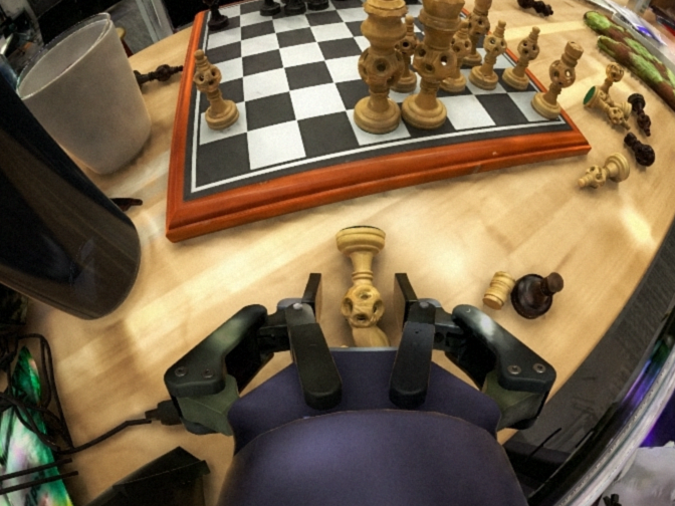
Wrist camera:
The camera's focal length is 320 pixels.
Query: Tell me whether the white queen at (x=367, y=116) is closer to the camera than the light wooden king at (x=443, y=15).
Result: no
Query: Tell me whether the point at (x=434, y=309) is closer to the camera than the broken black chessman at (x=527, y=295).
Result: yes
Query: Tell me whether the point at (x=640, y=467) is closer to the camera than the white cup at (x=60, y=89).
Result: no
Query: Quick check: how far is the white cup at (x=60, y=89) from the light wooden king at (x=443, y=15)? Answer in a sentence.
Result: The vector from the white cup at (x=60, y=89) to the light wooden king at (x=443, y=15) has a length of 260 mm.
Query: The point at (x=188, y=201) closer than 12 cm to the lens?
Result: no
